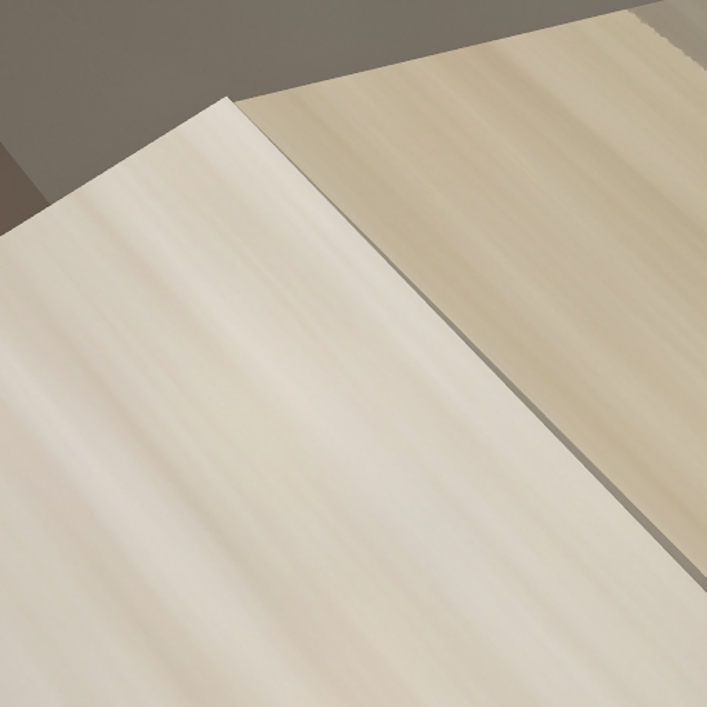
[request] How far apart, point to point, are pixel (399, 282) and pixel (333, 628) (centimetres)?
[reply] 8.8 cm
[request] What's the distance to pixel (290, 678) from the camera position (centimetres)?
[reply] 37.4 cm
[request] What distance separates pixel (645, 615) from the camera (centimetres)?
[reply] 38.4 cm
